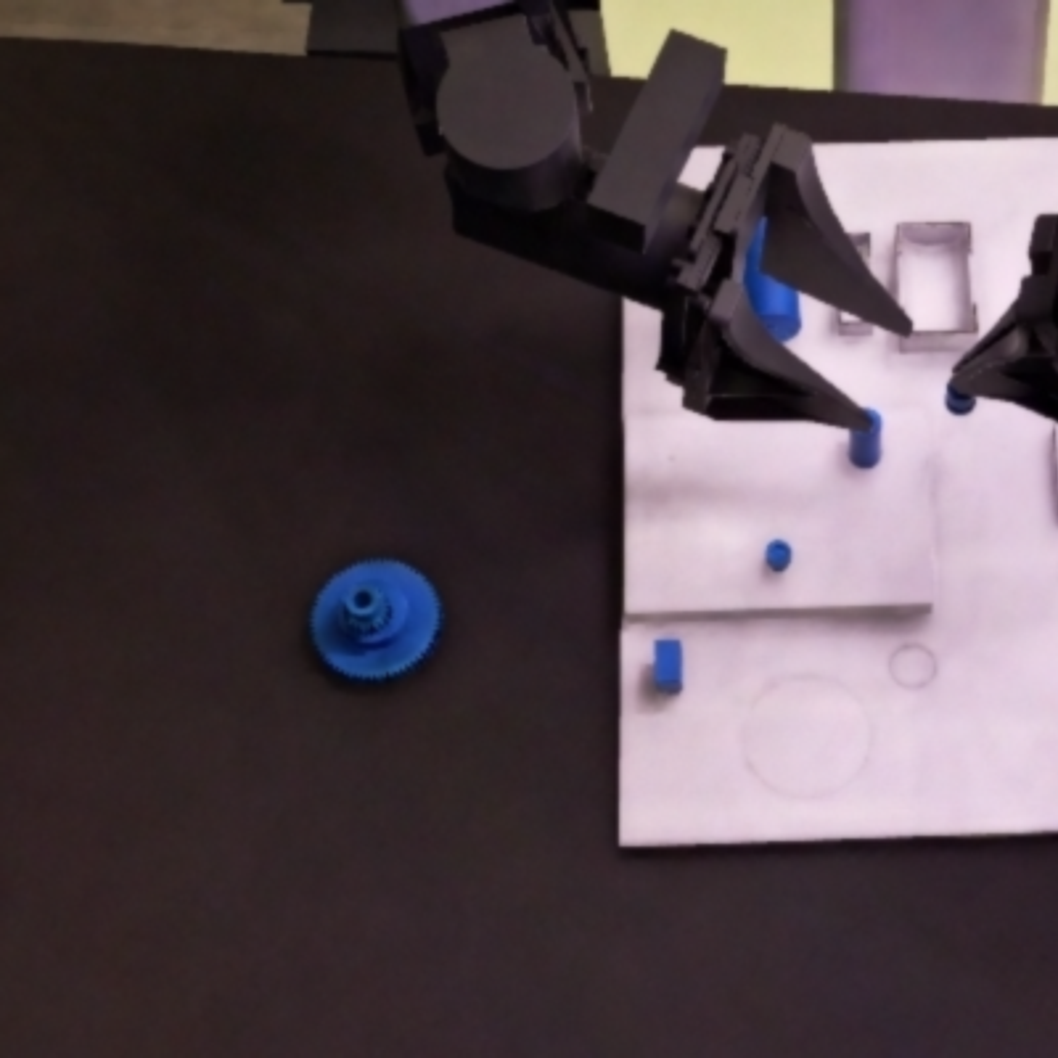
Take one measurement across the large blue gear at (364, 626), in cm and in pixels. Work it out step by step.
Actual size ≈ 6.2 cm
Edges: (317, 651), (434, 592)
Apparent size = √((434 - 317)² + (651 - 592)²) = 131 px
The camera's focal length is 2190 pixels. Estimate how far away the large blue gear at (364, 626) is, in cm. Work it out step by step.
Depth = focal length × actual size / apparent size = 2190 × 6.2 / 131 = 103.6 cm
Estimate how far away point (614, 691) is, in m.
1.064
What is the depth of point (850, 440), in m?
1.071
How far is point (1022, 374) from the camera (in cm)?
96.7
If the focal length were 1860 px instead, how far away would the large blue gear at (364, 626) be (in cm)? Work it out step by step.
Depth = focal length × actual size / apparent size = 1860 × 6.2 / 131 = 88.0 cm
